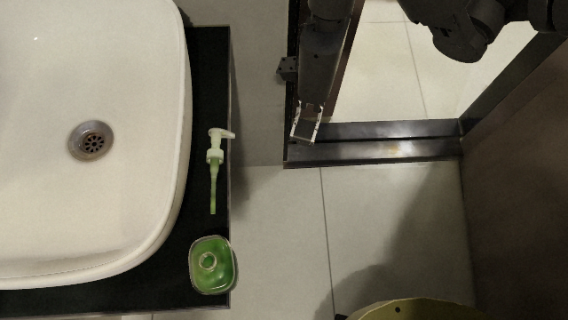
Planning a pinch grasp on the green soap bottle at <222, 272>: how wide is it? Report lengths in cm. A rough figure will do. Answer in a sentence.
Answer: It measures about 6 cm.
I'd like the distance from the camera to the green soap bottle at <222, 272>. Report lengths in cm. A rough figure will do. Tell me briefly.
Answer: Maybe 43 cm.
